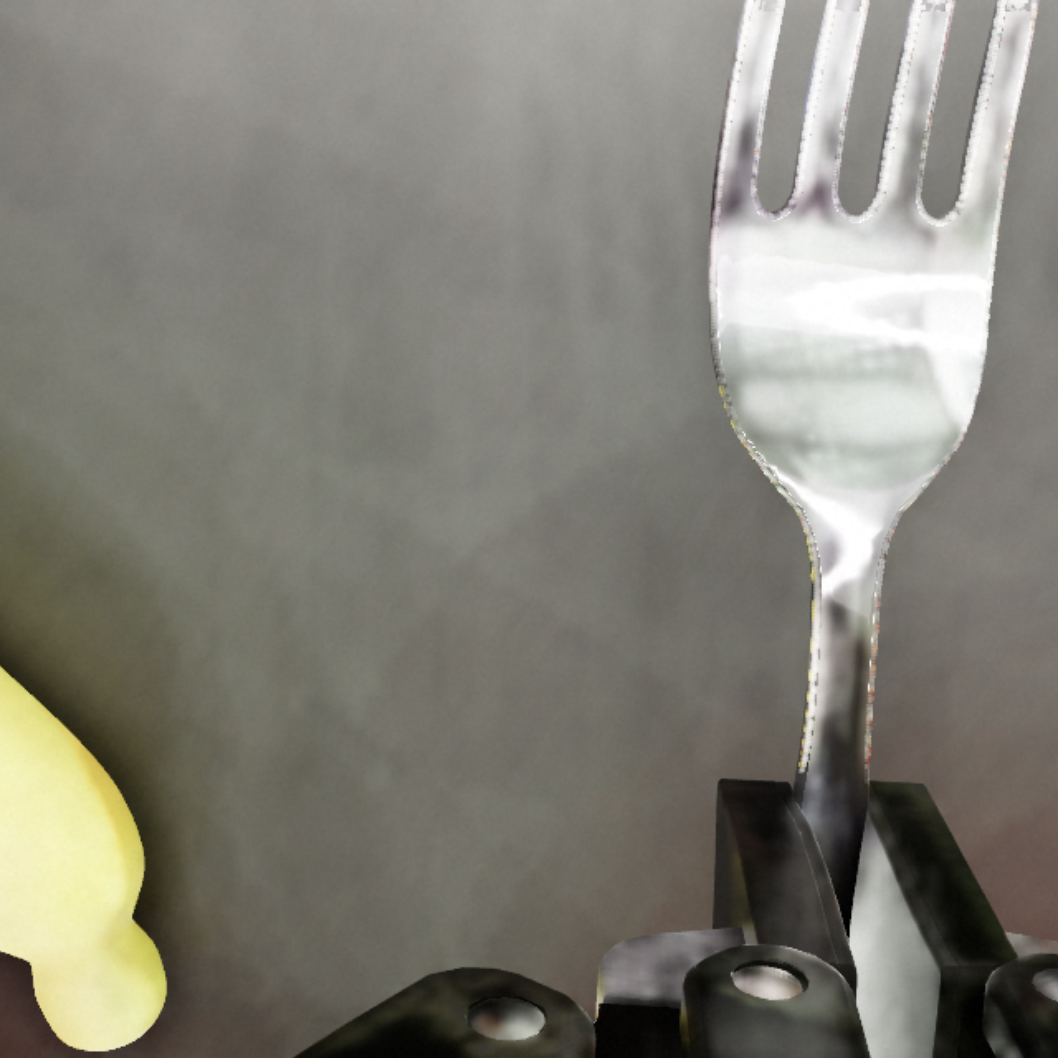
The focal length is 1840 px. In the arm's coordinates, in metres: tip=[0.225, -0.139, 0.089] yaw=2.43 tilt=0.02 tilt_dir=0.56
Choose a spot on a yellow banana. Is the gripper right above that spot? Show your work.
Yellow banana: at (2, 792)
Where the gripper would land: (736, 635)
Gap right in the picture ≈ -0.087 m
Gap up in the picture ≈ -0.013 m
Picture right, in the arm's axes = (cos(yaw), sin(yaw)) = (cos(2.43), sin(2.43)) = (-0.757, 0.653)
Picture up, in the arm's axes = (-sin(yaw), cos(yaw)) = (-0.653, -0.757)
Move = gap right * picture right + gap up * picture up = -0.087 * (-0.757, 0.653) + (-0.013) * (-0.653, -0.757) = (0.074, -0.047) m
Target = tip + move = (0.225, -0.139) + (0.074, -0.047) = (0.299, -0.186) m
Length of the move = sqrt(0.074^2 + (-0.047)^2) = 0.088 m
Lined up (within 0.02 m)? 0.088 >= 0.02, so no
